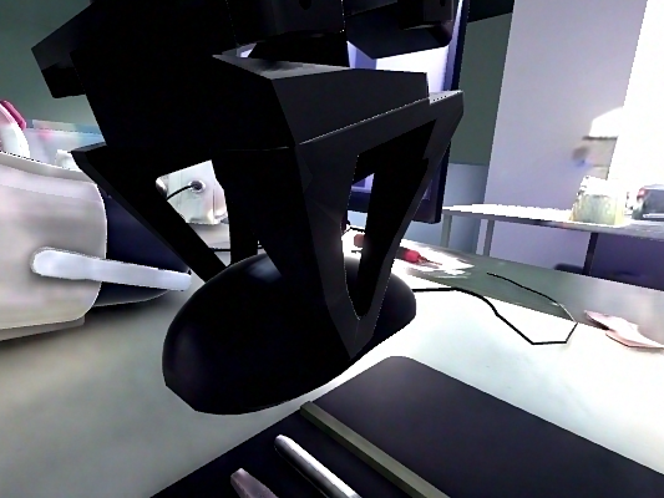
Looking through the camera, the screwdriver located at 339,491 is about 14.6 cm away.
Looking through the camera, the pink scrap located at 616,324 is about 35.7 cm away.
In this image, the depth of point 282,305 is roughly 10.6 cm.
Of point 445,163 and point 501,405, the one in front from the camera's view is point 501,405.
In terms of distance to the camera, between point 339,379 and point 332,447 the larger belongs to point 339,379.
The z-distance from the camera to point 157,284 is 30.0 cm.
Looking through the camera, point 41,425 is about 18.1 cm away.
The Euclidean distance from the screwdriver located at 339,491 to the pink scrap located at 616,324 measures 34.5 cm.
